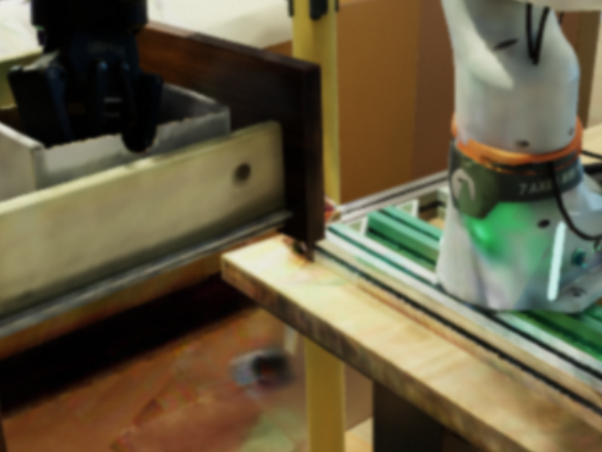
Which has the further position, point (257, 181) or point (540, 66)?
point (540, 66)

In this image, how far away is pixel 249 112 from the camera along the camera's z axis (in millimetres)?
732

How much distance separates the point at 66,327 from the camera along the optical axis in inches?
87.37

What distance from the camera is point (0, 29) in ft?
6.36

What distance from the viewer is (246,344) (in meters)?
2.52

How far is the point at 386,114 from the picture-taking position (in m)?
2.62

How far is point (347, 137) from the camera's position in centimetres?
256.4

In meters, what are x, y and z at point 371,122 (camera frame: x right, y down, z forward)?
(0.168, -0.247, 2.598)

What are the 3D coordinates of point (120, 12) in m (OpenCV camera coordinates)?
(-0.108, -0.128, 0.649)

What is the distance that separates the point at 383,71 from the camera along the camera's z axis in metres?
2.56

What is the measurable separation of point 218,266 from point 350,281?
1300mm

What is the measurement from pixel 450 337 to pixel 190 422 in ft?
4.19

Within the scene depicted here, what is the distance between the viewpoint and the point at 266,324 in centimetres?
260.8

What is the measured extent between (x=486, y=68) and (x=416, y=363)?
11.05 inches

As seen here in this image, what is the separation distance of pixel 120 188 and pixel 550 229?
1.605 feet

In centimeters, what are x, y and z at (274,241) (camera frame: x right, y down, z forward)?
(-3.1, 1.8, 127.4)

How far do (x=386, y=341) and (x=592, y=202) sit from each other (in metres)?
0.24

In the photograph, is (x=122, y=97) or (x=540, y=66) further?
(x=540, y=66)

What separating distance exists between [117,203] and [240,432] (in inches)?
63.69

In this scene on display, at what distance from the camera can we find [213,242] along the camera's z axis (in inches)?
27.14
